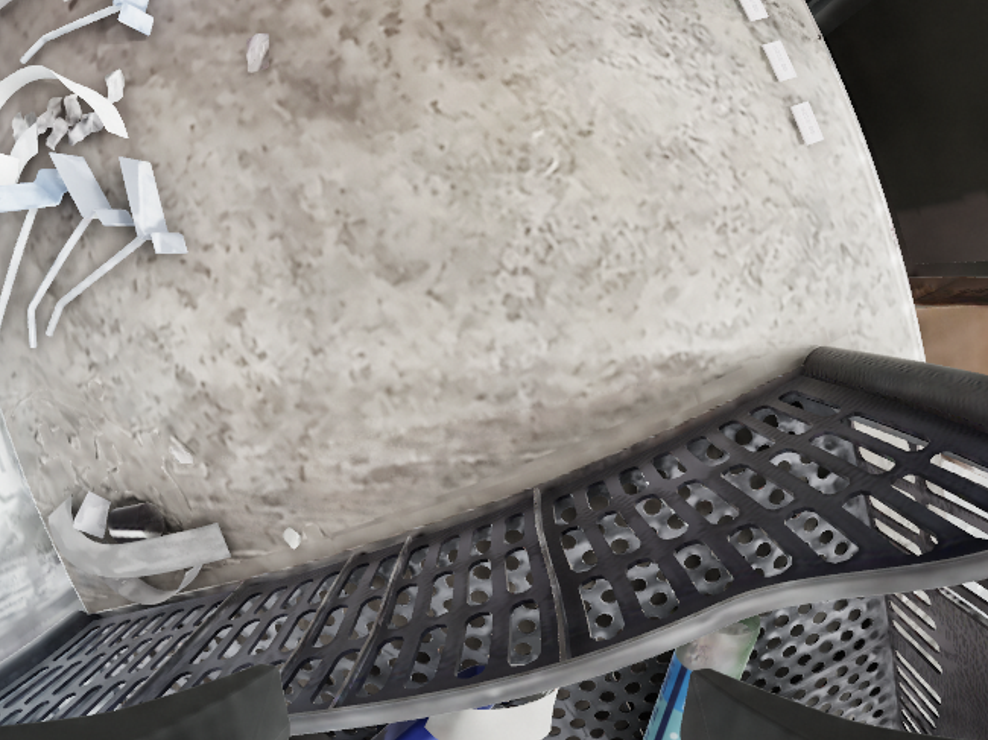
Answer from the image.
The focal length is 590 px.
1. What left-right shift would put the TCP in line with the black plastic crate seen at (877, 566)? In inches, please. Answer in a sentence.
The TCP must translate sideways to align with the black plastic crate seen at (877, 566), by 3.7 inches to the right.
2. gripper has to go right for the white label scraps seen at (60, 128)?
no
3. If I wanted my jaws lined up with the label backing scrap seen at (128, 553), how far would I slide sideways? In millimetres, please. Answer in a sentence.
The sideways correction needed to align the end effector with the label backing scrap seen at (128, 553) is 194 millimetres to the left.
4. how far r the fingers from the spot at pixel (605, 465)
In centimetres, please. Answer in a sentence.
From the end effector fingertips to the spot at pixel (605, 465) it is 20.0 centimetres.
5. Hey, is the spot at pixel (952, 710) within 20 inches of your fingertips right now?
yes
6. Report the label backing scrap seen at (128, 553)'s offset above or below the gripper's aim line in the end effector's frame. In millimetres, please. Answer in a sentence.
The up/down offset of the label backing scrap seen at (128, 553) from the tool axis, in gripper coordinates, is 76 millimetres down.
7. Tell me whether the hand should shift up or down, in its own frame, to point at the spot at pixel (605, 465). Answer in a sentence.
In the gripper's own frame, the vertical direction toward the spot at pixel (605, 465) is down.
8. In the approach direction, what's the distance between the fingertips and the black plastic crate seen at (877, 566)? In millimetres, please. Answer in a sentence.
The approach-axis offset between the TCP and the black plastic crate seen at (877, 566) is 38 millimetres.
